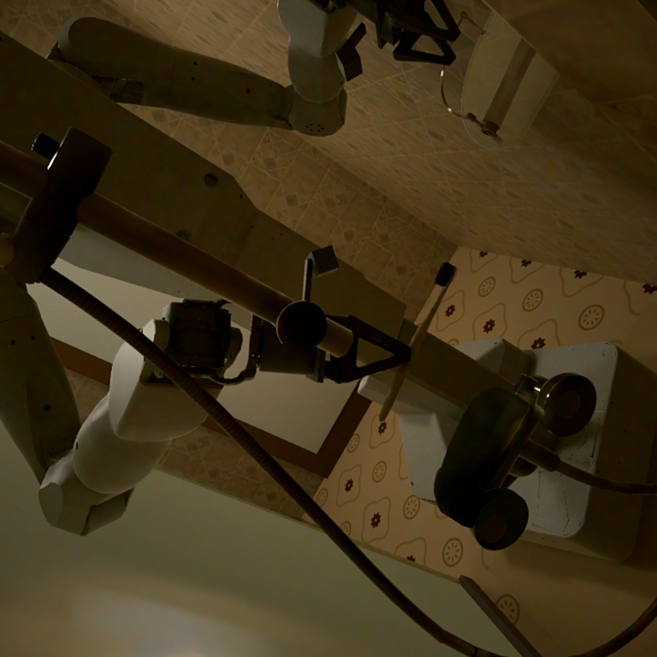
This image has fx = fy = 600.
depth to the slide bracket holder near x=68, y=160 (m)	0.421
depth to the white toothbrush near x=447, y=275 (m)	0.639
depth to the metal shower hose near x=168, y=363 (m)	0.480
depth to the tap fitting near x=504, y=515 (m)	0.606
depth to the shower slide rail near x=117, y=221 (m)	0.444
